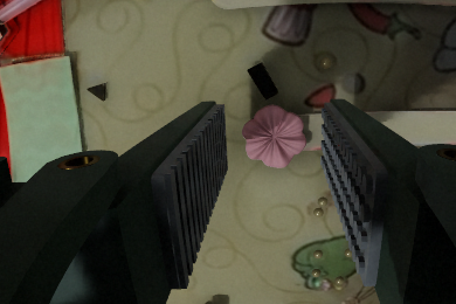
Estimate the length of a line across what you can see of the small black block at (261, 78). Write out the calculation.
Actual size ≈ 1.4 cm
Edges: (254, 65), (272, 96)
Size in the image = √((272 - 254)² + (96 - 65)²) = 36 px
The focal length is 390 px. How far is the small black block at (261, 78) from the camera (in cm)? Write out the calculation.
Distance = focal length · actual size / size in the image = 390 · 1.4 / 36 = 15.2 cm
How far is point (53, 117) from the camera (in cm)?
14.4
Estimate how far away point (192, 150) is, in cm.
7.4
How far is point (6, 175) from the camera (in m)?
0.049
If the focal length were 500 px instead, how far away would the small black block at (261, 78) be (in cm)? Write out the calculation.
Distance = focal length · actual size / size in the image = 500 · 1.4 / 36 = 19.4 cm
